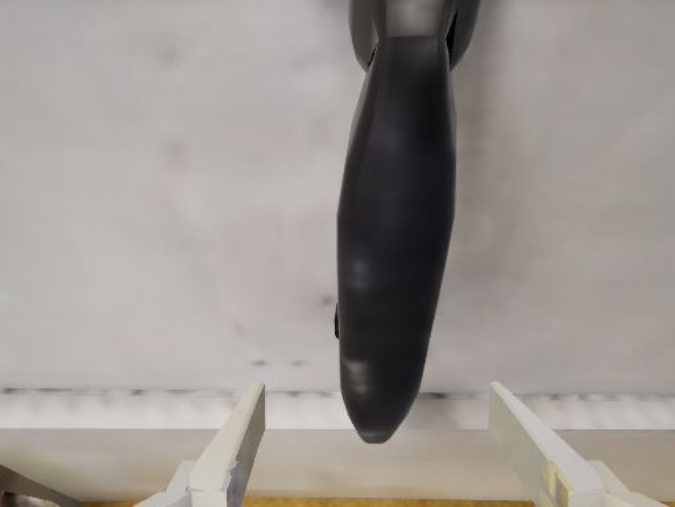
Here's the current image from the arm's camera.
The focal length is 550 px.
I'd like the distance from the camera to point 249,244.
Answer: It's about 22.2 centimeters away.
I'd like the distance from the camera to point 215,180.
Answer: It's about 19.2 centimeters away.
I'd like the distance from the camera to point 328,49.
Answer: It's about 15.1 centimeters away.
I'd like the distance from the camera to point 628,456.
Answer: It's about 39.0 centimeters away.
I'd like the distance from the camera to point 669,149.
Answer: It's about 18.0 centimeters away.
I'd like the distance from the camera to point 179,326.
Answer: It's about 27.8 centimeters away.
